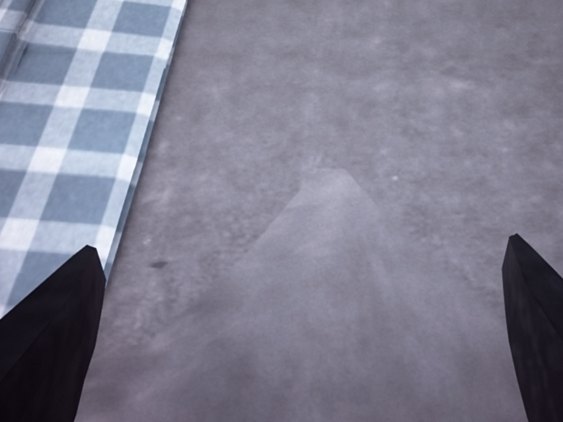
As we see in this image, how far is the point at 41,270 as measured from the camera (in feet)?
0.905

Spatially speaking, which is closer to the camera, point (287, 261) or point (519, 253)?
point (519, 253)

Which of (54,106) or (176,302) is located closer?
(176,302)

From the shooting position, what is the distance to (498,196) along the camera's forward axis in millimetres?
301

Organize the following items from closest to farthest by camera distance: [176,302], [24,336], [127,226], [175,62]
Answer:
[24,336] → [176,302] → [127,226] → [175,62]

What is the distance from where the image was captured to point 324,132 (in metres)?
0.327

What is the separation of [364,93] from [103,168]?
5.30 inches

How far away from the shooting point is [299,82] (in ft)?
1.141

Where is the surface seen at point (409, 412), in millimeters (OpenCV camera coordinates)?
(48, 75, 245)

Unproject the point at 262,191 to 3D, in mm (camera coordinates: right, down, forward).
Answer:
(-9, -9, 307)

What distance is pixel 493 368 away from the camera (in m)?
0.253

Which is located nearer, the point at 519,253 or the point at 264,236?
the point at 519,253

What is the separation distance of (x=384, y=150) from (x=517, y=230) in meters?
0.073

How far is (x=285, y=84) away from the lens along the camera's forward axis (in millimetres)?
347

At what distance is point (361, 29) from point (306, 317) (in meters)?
0.181

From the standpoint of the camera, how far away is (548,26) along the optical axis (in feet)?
1.210

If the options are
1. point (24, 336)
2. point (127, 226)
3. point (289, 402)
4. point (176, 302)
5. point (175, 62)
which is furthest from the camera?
point (175, 62)

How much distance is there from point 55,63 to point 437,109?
194 mm

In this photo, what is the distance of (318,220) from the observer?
297mm

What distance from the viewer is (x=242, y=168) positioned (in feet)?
1.035

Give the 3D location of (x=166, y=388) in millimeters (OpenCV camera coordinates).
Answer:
(-43, 67, 254)

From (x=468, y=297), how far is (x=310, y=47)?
0.549 feet
